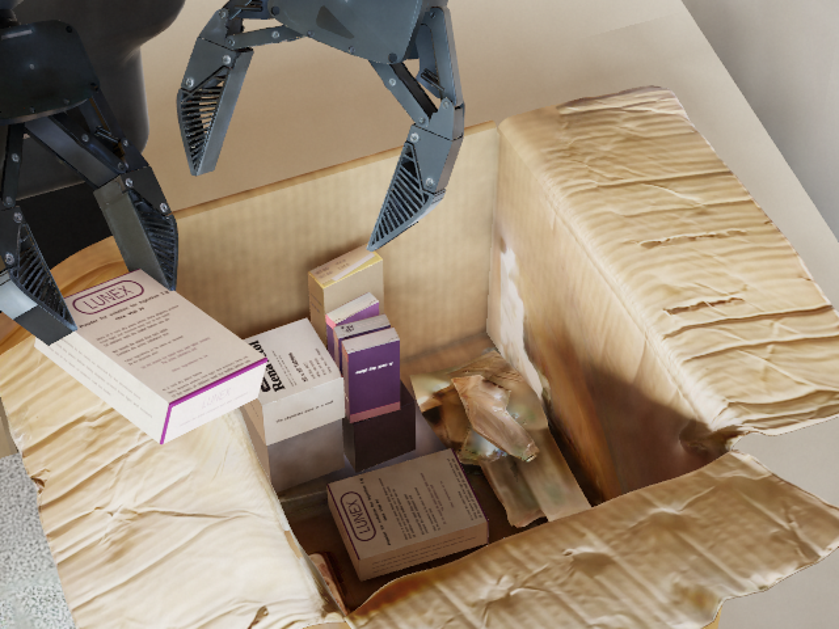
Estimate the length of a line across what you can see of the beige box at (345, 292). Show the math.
Real span: about 6.2 cm
Opposite edges: (310, 314), (382, 270)
Span in pixels = sqrt((382 - 310)^2 + (314 - 270)^2) = 84 px
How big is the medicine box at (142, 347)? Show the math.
Real span: about 10.6 cm
Opposite edges: (72, 294), (228, 411)
Span in pixels = sqrt((228 - 72)^2 + (411 - 294)^2) = 195 px
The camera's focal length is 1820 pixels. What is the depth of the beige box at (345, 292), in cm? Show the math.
Distance from the camera = focal length * real span / span in pixels = 1820 * 6.2 / 84 = 134.3 cm
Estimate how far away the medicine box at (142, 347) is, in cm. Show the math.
Distance from the camera = focal length * real span / span in pixels = 1820 * 10.6 / 195 = 98.9 cm
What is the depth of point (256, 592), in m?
1.038
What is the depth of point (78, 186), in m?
1.664
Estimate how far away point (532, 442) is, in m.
1.356
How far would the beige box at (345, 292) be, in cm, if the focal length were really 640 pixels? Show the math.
Distance from the camera = focal length * real span / span in pixels = 640 * 6.2 / 84 = 47.2 cm
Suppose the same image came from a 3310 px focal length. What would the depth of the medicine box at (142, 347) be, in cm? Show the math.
Distance from the camera = focal length * real span / span in pixels = 3310 * 10.6 / 195 = 179.9 cm
